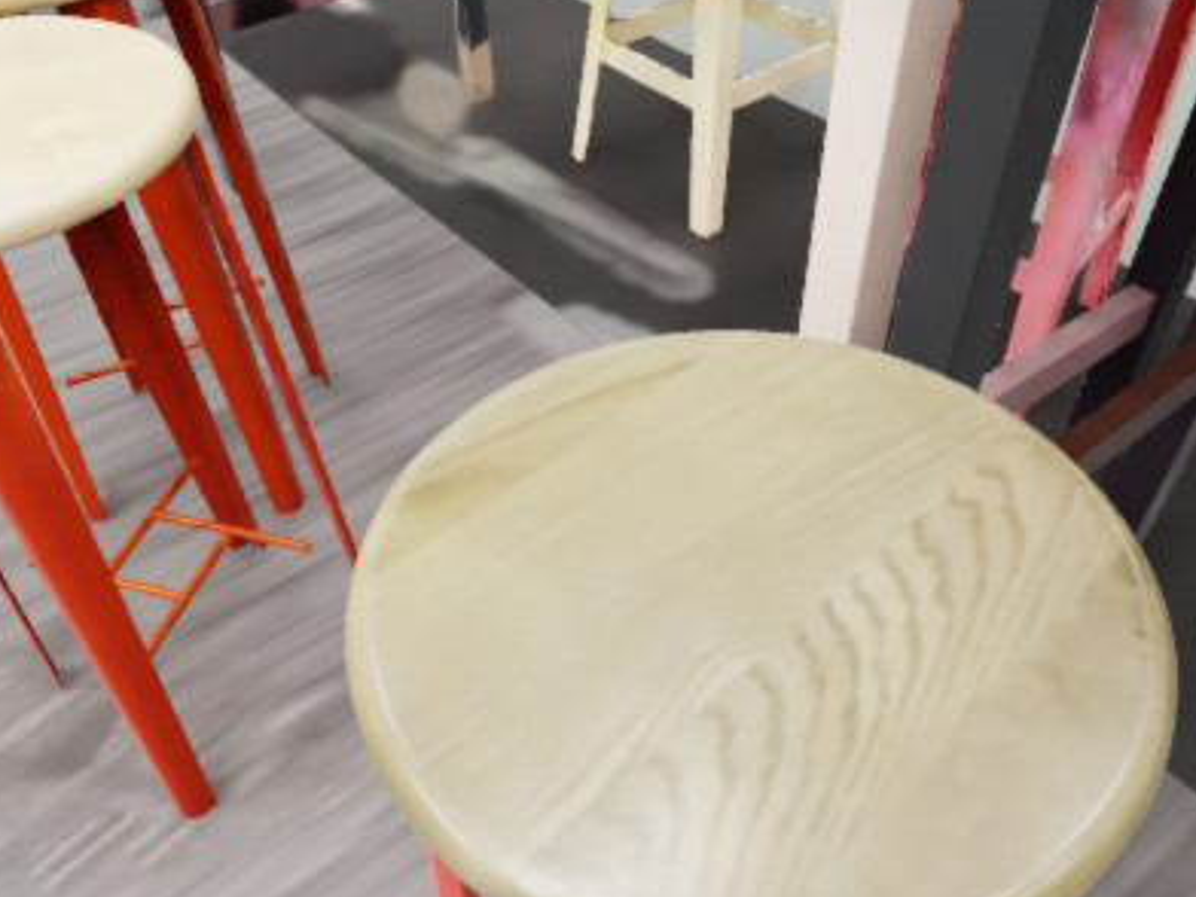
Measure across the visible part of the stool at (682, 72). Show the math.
True span ~ 35.9 cm
Edges: (586, 60), (786, 86)
Span in the image = sqrt((786 - 586)**2 + (86 - 60)**2) = 202 px
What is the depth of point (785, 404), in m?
0.514
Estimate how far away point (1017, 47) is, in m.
0.543
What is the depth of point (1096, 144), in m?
1.216
